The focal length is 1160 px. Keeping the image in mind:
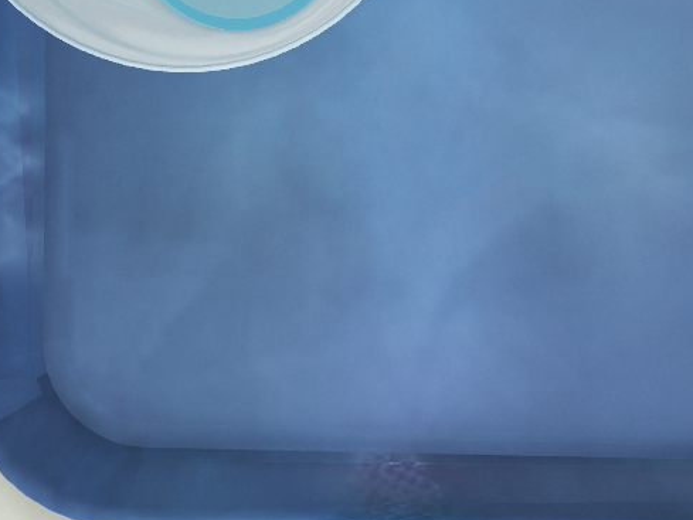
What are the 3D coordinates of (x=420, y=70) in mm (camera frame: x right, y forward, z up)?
(16, 243, 40)

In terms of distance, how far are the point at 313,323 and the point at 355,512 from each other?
40 mm

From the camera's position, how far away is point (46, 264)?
247mm

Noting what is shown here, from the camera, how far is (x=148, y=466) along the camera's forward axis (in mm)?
247

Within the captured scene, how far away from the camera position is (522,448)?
249mm

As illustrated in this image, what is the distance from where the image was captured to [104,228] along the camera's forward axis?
9.70 inches

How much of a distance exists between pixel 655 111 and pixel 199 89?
97 millimetres

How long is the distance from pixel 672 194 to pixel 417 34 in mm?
64

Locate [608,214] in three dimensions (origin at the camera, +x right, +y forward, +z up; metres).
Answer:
(0.056, 0.245, 0.010)

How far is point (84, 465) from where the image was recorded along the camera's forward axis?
0.245 meters

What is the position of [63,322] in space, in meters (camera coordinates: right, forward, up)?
(-0.061, 0.248, -0.013)

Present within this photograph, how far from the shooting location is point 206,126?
245 mm

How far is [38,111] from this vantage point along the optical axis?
0.798 ft

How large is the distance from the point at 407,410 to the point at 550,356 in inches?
1.29

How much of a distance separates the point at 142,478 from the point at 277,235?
58 mm

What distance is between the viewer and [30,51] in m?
0.241

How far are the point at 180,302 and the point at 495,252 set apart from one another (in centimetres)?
6.8

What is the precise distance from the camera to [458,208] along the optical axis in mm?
245
